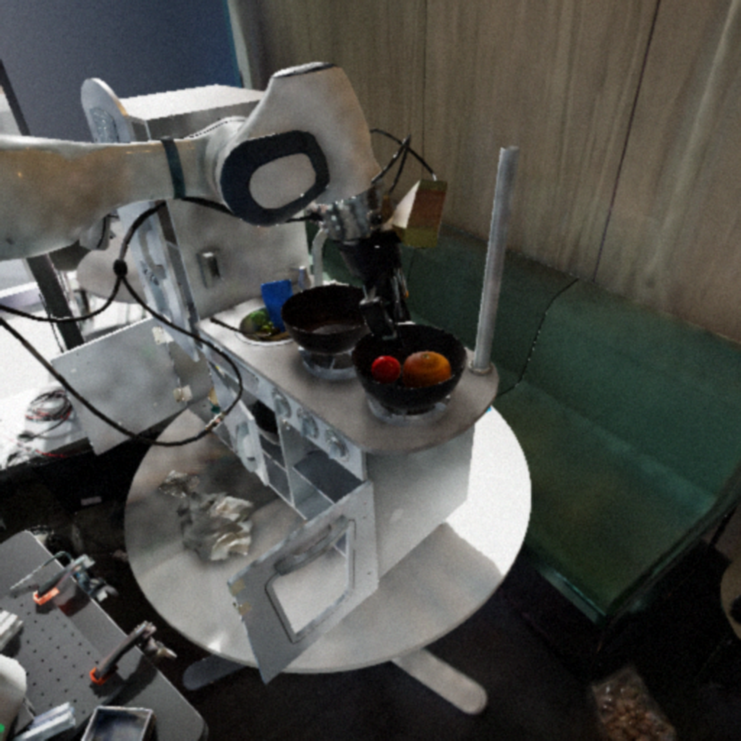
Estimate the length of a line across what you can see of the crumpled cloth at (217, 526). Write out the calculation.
Physical size ~ 16.0 cm
Edges: (181, 525), (251, 528)
Size in the image = sqrt((251 - 181)**2 + (528 - 525)**2) = 70 px
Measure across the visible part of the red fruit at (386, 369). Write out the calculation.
Physical size ~ 4.4 cm
Edges: (372, 369), (400, 369)
Size in the image = 400 - 372 = 28 px
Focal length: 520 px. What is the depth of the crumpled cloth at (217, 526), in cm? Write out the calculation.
Depth = focal length * physical size / size in the image = 520 * 16.0 / 70 = 118.9 cm
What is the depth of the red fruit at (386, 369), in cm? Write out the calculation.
Depth = focal length * physical size / size in the image = 520 * 4.4 / 28 = 81.7 cm
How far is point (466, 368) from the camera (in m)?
0.89
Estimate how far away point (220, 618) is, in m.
1.01
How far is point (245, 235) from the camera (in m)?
1.05
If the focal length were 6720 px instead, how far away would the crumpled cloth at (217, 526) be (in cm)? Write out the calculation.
Depth = focal length * physical size / size in the image = 6720 * 16.0 / 70 = 1536.0 cm
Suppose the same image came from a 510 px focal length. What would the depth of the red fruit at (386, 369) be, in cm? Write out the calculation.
Depth = focal length * physical size / size in the image = 510 * 4.4 / 28 = 80.1 cm
